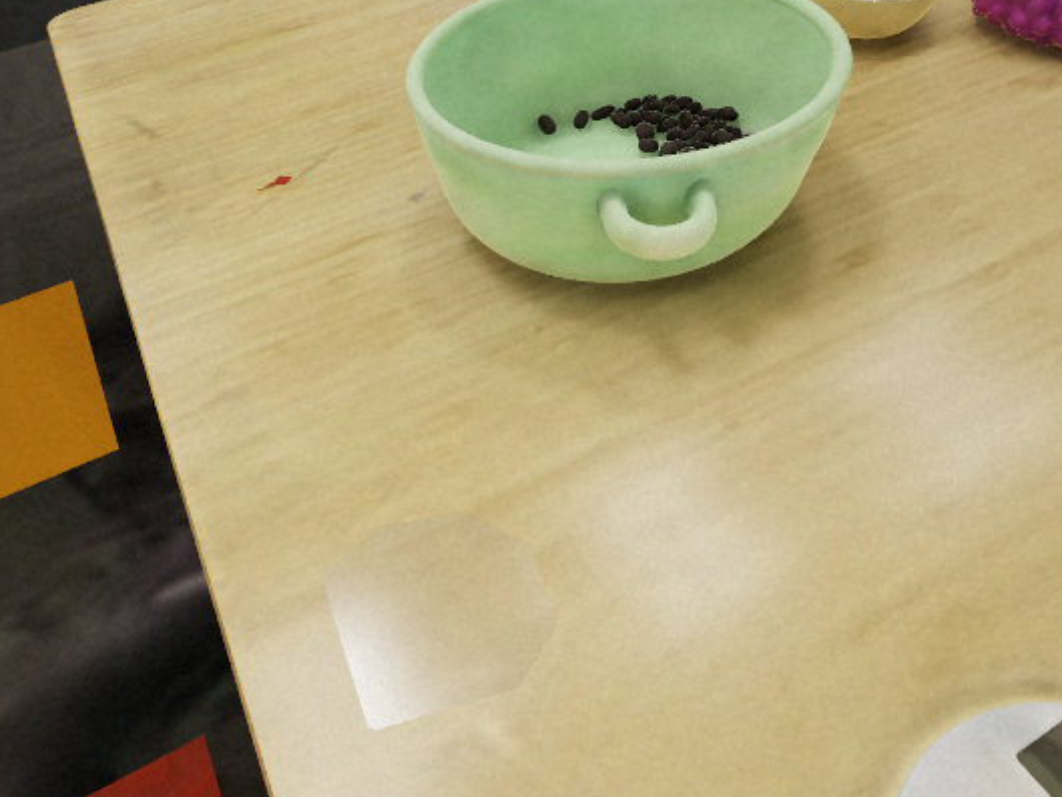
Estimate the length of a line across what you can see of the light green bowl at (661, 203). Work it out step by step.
Physical span ~ 13.1 cm
Opposite edges: (422, 137), (824, 137)
Span in pixels = 824 - 422 = 402 px
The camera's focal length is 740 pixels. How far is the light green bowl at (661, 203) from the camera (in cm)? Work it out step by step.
Distance from the camera = focal length * physical span / span in pixels = 740 * 13.1 / 402 = 24.1 cm
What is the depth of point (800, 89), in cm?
28.4
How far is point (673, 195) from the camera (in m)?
0.225
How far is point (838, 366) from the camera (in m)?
0.237
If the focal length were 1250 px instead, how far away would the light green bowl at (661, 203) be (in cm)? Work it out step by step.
Distance from the camera = focal length * physical span / span in pixels = 1250 * 13.1 / 402 = 40.7 cm
